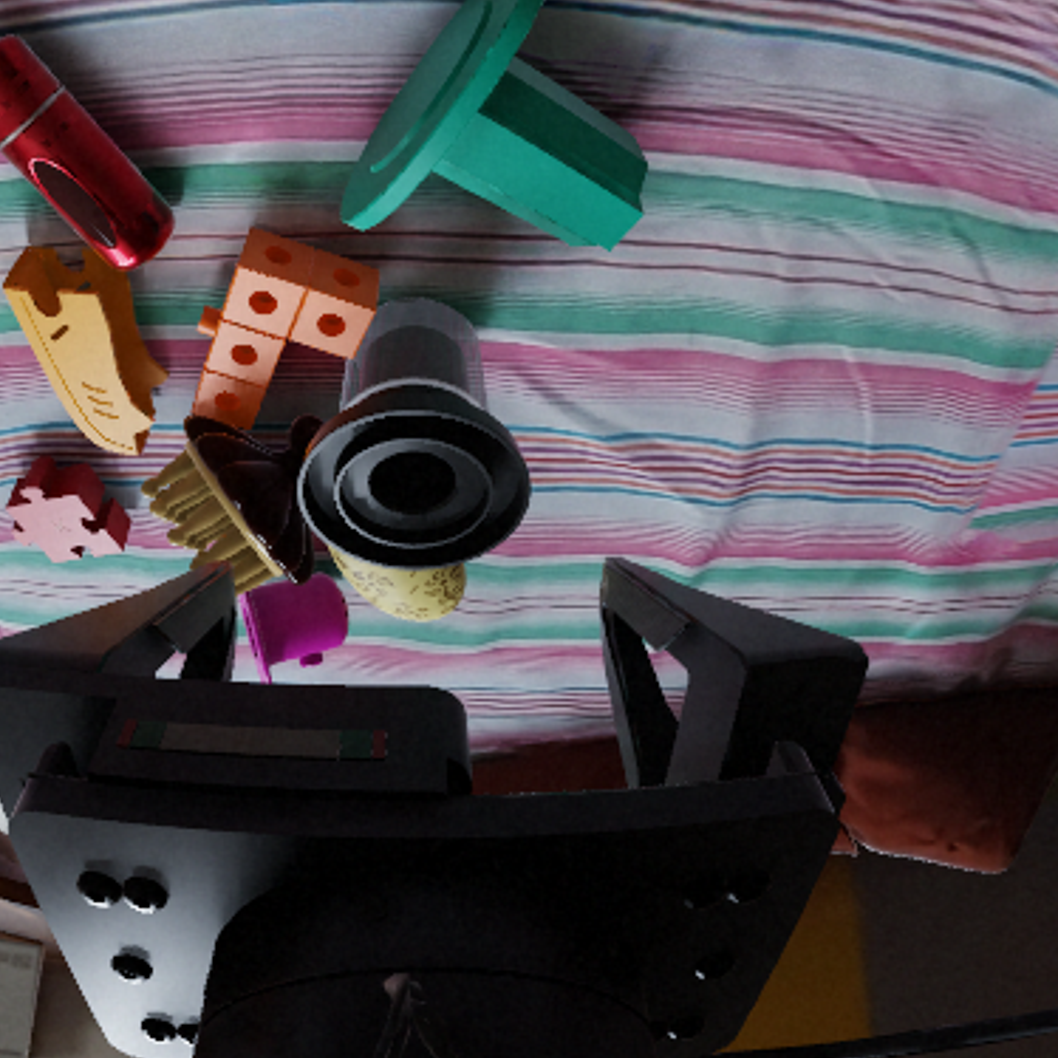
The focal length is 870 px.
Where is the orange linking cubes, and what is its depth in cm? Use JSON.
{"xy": [239, 355], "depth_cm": 25.5}
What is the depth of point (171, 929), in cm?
9.5
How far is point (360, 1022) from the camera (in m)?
0.07
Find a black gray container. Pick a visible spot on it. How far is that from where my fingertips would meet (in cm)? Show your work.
Where the fingertips would meet: at (421, 593), depth ≈ 19.2 cm
Black gray container: at (420, 400), depth ≈ 20.8 cm
Ahead = object depth − fingertip depth = 20.8 − 19.2 = 1.6 cm
Right of the fingertips ≈ 0.0 cm
Down from the fingertips ≈ -4.4 cm
Total distance = √(ahead² + right² + down²) = √(1.6² + 0.0² + (-4.4)²) = 4.7 cm
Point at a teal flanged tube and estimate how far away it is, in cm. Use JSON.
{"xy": [471, 97], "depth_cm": 17.2}
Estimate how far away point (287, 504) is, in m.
0.26
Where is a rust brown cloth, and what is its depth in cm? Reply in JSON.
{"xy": [985, 745], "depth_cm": 41.1}
